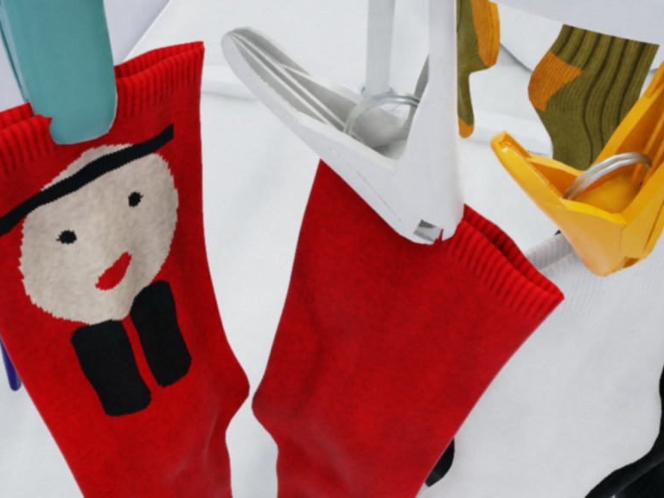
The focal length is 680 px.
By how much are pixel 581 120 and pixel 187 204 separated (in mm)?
326

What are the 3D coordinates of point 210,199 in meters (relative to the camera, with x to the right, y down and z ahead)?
(-0.110, -0.045, 0.617)

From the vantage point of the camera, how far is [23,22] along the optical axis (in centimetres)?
12.2

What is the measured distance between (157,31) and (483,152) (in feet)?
1.330

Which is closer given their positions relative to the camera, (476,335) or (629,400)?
(476,335)

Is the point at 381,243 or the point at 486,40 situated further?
the point at 486,40

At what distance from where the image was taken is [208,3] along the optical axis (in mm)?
836

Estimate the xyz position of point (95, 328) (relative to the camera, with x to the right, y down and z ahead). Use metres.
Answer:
(-0.066, 0.022, 0.192)

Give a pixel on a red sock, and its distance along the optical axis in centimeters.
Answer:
[85,334], 19.3 centimeters

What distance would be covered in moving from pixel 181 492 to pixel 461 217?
0.593ft

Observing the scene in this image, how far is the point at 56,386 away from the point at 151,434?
4.1 centimetres

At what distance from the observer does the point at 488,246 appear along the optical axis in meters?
0.139

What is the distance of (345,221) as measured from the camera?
0.169 meters

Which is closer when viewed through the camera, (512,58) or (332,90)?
(332,90)

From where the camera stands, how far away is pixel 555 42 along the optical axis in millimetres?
428

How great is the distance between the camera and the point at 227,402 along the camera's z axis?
25.9cm

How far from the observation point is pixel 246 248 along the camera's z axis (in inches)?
22.83

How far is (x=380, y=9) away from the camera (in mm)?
592
